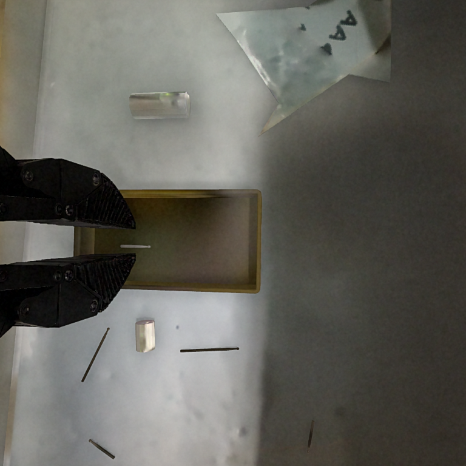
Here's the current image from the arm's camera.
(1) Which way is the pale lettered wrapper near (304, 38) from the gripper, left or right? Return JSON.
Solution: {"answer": "right"}
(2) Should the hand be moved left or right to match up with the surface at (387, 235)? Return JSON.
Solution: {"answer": "right"}
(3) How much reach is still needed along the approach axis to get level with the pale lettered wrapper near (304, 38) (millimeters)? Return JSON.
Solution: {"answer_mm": 29}
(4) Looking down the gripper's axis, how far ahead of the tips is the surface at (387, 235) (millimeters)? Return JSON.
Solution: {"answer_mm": 32}
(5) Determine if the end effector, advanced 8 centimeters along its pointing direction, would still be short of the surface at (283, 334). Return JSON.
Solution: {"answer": false}
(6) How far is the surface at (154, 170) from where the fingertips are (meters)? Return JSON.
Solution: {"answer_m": 0.061}
